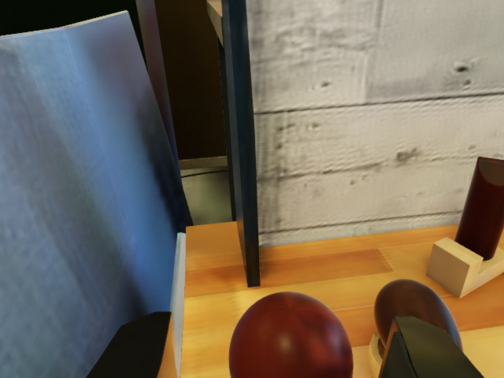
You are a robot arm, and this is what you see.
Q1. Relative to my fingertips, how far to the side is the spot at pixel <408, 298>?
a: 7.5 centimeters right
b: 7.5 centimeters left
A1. a

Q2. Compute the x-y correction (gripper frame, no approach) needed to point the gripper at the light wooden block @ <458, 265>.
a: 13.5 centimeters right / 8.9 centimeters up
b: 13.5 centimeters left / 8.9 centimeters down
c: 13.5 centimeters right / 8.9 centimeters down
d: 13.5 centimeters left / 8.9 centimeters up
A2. c

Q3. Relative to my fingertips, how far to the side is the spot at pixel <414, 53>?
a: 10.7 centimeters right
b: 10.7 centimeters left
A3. a

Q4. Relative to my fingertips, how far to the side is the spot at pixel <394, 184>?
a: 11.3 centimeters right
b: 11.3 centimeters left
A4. a

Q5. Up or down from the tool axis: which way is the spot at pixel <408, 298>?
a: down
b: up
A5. a

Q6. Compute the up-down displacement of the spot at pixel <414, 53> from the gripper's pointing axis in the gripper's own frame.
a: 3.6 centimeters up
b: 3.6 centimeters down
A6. a

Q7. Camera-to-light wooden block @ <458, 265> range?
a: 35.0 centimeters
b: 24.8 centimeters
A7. b

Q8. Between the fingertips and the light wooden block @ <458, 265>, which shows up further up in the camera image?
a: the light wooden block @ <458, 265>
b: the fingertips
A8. a

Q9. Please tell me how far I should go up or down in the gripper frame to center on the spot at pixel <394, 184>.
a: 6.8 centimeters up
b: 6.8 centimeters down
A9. b

